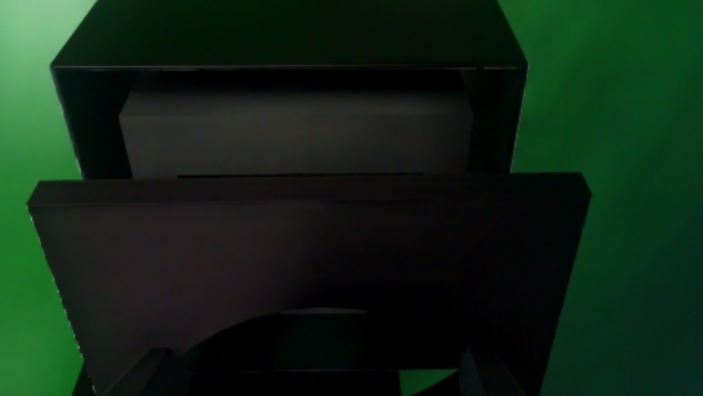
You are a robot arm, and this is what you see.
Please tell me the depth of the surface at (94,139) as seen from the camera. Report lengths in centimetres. roughly 15.3 centimetres
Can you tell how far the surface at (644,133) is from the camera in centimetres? roughly 22.1 centimetres
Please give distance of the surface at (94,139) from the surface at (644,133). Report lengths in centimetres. roughly 16.6 centimetres
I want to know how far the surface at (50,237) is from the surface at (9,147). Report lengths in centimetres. roughly 12.6 centimetres
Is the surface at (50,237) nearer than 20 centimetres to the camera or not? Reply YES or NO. YES
